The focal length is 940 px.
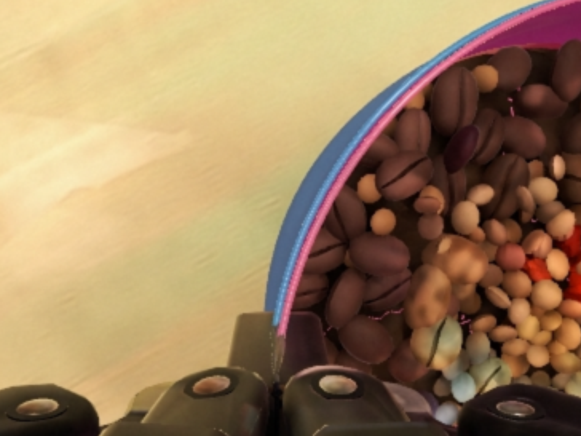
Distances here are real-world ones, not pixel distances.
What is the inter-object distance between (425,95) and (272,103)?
0.284 feet

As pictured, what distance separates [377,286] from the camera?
16.1cm

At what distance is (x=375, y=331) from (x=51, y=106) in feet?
0.362

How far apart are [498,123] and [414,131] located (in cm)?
1.9

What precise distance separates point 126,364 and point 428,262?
111 mm

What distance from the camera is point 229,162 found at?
0.244 meters

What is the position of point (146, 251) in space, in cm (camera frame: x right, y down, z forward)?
(-3.7, 0.9, 24.1)

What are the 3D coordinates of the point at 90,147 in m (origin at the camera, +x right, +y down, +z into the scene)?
(-0.050, -0.017, 0.233)

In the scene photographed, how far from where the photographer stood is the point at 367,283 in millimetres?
162

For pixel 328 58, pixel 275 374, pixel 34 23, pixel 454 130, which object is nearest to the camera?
pixel 275 374

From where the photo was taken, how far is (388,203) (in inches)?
6.31

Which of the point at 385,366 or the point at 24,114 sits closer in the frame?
the point at 385,366

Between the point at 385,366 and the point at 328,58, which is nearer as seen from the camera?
the point at 385,366

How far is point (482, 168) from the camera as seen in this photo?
169 millimetres

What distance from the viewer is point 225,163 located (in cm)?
24.4

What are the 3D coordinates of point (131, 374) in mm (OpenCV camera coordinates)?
(-42, 41, 245)

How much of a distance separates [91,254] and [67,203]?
0.014m

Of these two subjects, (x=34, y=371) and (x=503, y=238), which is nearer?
(x=503, y=238)

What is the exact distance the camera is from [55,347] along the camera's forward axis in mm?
239

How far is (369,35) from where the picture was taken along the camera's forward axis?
9.81 inches

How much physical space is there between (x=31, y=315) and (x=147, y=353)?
32 mm

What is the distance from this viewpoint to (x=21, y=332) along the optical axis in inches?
9.28

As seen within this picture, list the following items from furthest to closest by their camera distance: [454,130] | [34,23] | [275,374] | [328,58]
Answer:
[328,58]
[34,23]
[454,130]
[275,374]
